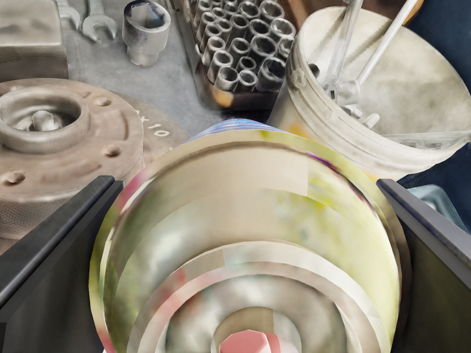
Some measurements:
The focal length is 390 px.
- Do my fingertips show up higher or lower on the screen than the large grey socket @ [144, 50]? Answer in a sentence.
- In the photo, the fingertips appear lower than the large grey socket @ [144, 50].
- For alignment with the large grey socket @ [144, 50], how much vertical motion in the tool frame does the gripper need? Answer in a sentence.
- In the wrist camera image, the vertical offset of the large grey socket @ [144, 50] from the gripper's pointing line is 42 millimeters up.
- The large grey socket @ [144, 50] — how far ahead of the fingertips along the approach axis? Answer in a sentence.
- The remaining forward travel before the fingers are even with the large grey socket @ [144, 50] is 398 millimeters.
